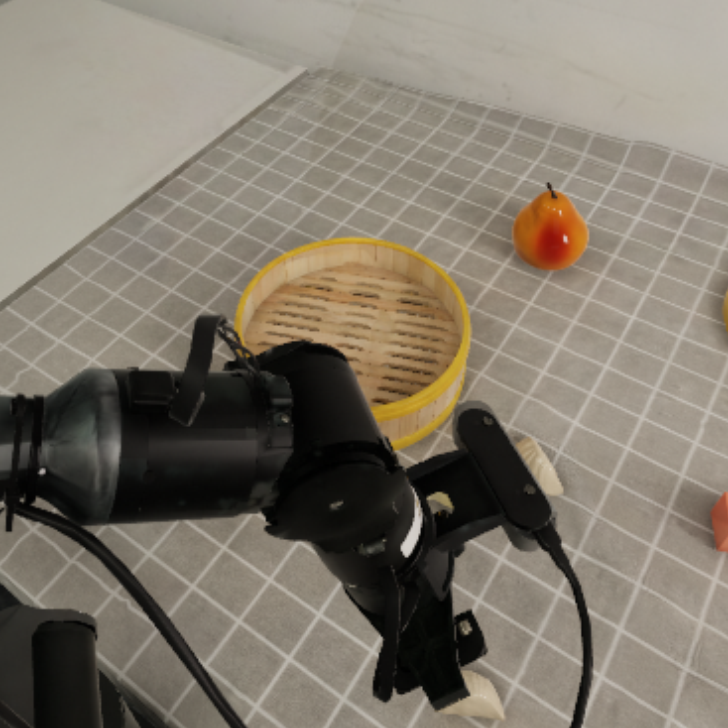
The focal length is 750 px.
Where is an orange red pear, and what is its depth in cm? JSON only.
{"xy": [560, 231], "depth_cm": 77.7}
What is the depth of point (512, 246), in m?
0.851
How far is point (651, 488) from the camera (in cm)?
63.6
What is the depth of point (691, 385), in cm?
70.9
